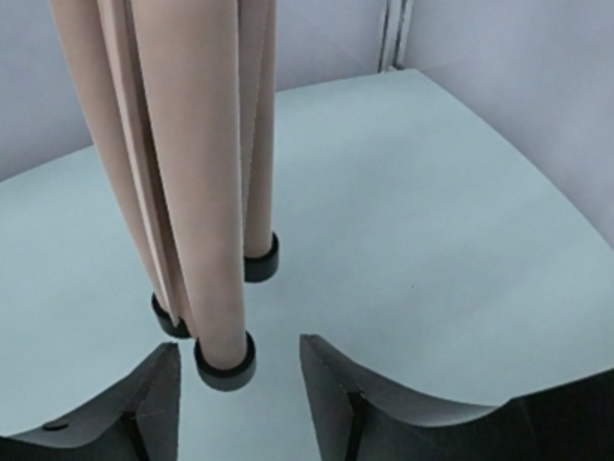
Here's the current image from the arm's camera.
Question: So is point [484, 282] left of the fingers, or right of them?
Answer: Right

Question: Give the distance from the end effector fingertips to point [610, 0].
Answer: ~38.3 cm

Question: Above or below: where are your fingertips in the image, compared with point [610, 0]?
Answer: Below

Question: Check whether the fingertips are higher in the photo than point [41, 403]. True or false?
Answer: True

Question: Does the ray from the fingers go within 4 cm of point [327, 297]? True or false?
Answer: False

